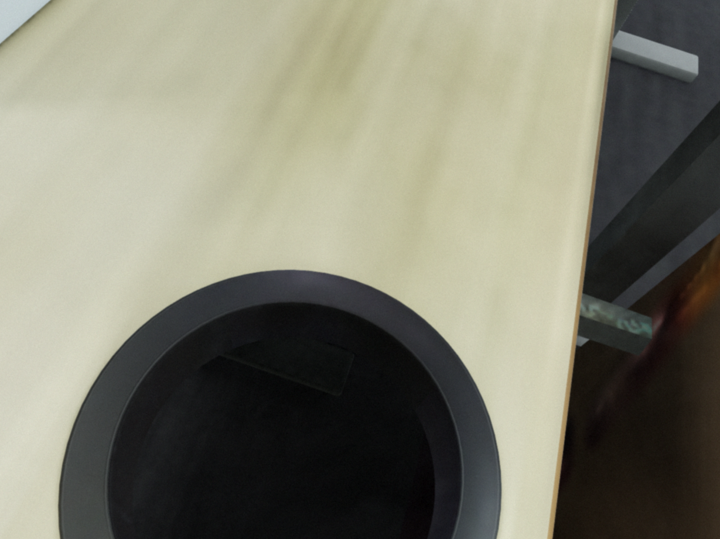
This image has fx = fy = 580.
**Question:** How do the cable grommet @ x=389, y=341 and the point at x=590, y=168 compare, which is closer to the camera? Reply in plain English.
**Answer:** The cable grommet @ x=389, y=341 is closer to the camera.

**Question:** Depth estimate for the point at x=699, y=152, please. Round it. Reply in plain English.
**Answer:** About 65 centimeters from the camera.

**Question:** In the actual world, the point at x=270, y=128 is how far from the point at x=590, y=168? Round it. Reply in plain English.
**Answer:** Around 10 centimeters.

